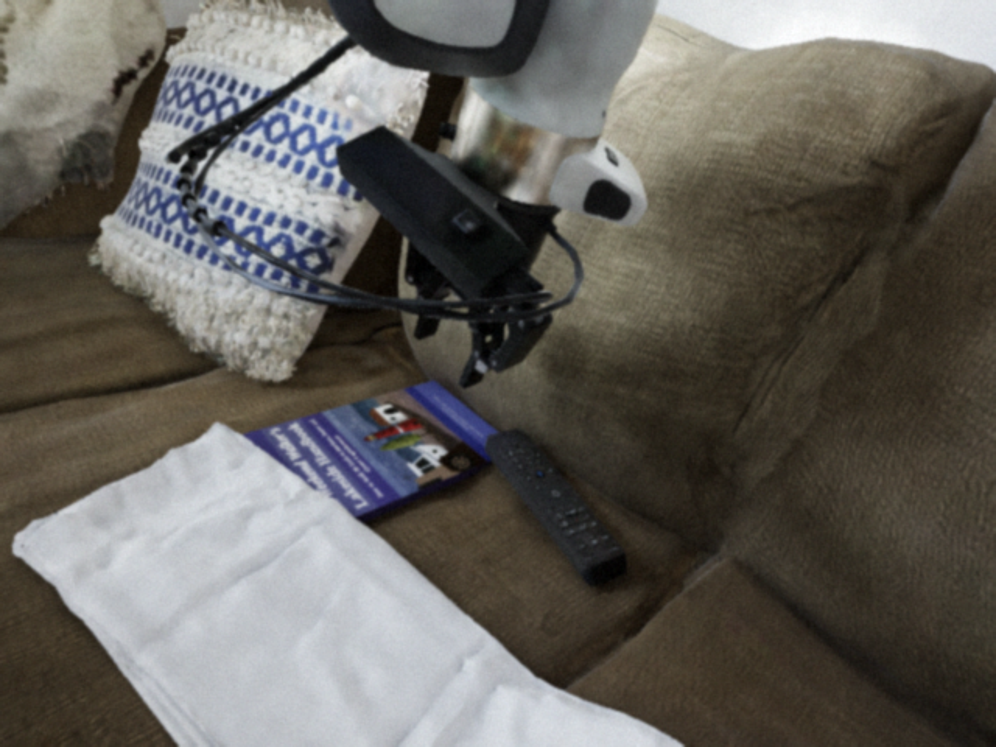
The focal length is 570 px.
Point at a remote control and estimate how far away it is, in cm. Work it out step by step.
Pixel: (559, 512)
Opposite edges: (501, 431), (614, 578)
Apparent size = √((614 - 501)² + (578 - 431)²) = 185 px
Real size ≈ 18.1 cm
Distance = focal length × real size / apparent size = 570 × 18.1 / 185 = 55.8 cm
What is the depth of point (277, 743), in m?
0.343
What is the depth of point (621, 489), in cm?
56.8
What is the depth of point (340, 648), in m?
0.391
